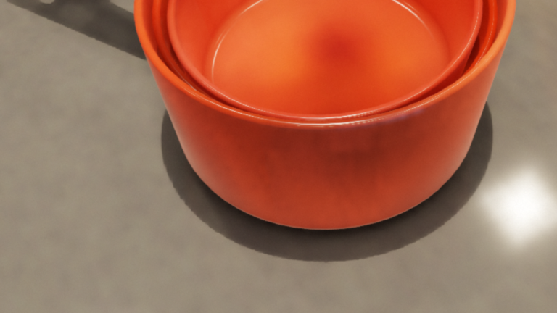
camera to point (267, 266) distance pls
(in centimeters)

About 19.5 cm.

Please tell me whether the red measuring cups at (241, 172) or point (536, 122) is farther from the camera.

Point (536, 122).

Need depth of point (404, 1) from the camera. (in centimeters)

About 22.2 cm.

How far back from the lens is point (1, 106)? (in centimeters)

About 23.7 cm.

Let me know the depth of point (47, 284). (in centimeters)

About 19.6 cm.

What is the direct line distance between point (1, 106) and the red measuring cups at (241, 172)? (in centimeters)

About 9.4 cm.

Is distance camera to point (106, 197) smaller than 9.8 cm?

No.

